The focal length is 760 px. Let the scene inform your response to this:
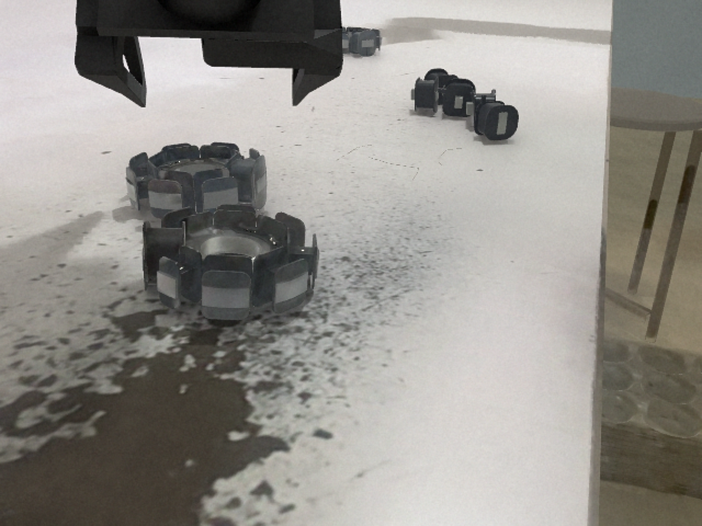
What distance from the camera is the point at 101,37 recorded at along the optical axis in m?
0.387

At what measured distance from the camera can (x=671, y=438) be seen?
1.404m

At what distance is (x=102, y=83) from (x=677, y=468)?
1.350 metres

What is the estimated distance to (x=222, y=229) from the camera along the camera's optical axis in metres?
0.390

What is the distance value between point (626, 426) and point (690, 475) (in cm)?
14.5

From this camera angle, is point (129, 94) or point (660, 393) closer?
point (129, 94)

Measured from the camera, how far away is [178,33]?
0.361 m

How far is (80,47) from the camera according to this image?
38.3 cm

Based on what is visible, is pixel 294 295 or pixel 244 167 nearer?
pixel 294 295

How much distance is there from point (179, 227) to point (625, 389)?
140.0 cm

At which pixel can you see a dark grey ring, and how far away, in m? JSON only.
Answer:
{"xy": [207, 262], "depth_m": 0.342}

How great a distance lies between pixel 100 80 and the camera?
1.289 feet

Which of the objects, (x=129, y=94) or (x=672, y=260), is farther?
(x=672, y=260)

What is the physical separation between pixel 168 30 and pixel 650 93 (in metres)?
1.839

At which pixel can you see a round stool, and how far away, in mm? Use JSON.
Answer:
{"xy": [635, 106], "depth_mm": 1808}

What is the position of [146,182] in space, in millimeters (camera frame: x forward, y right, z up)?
(453, -122, 48)

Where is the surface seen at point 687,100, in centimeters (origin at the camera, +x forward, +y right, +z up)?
(190.1, 84.3, 40.9)

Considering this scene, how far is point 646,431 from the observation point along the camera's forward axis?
1.421 metres

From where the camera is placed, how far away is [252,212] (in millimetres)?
406
